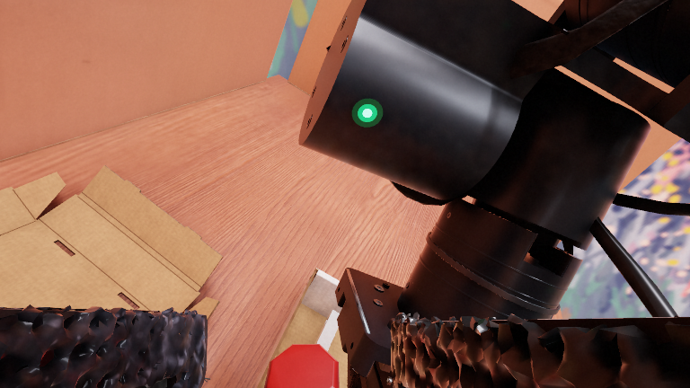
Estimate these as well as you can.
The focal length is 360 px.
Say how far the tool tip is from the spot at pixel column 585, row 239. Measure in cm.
Approx. 11.1 centimeters
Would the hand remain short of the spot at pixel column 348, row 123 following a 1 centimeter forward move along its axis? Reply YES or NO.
YES
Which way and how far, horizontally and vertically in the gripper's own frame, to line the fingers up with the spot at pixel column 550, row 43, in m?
Right: 0.065 meters; up: 0.077 meters
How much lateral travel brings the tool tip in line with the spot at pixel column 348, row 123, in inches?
Right: 0.4 inches
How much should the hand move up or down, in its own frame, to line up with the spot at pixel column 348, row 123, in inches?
Up: 2.3 inches
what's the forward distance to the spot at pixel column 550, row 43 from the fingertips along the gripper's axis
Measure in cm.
Approx. 1.6 centimeters
